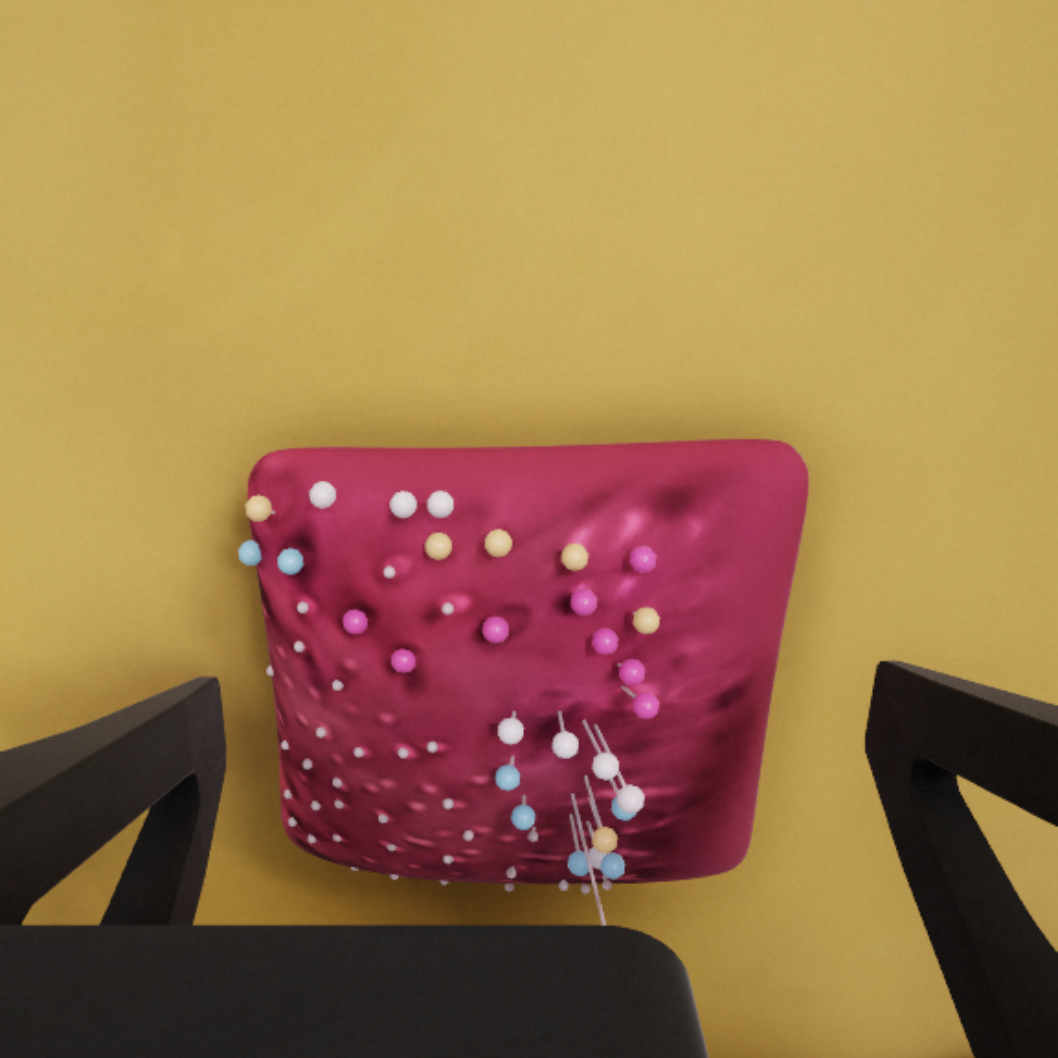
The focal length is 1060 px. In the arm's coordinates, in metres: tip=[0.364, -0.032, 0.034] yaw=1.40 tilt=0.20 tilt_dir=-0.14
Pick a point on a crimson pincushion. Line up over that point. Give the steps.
Crimson pincushion: pixel (575, 702)
Where the gripper would land: (541, 678)
Offset right in the image ≈ 0.006 m
Offset up in the image ≈ -0.004 m
Image right, in the arm's axes = (cos(yaw), sin(yaw)) = (cos(1.40), sin(1.40)) = (0.170, 0.985)
Image up, in the arm's axes = (-sin(yaw), cos(yaw)) = (-0.985, 0.170)
Move = offset right × image right + offset up × image up = 0.006 × (0.170, 0.985) + (-0.004) × (-0.985, 0.170) = (0.005, 0.005) m
New position = tip + move = (0.364, -0.032) + (0.005, 0.005) = (0.369, -0.027) m
Length of the move = √(0.005² + 0.005²) = 0.007 m
Lined up before moving (within 0.02 m)? 0.007 < 0.02, so yes
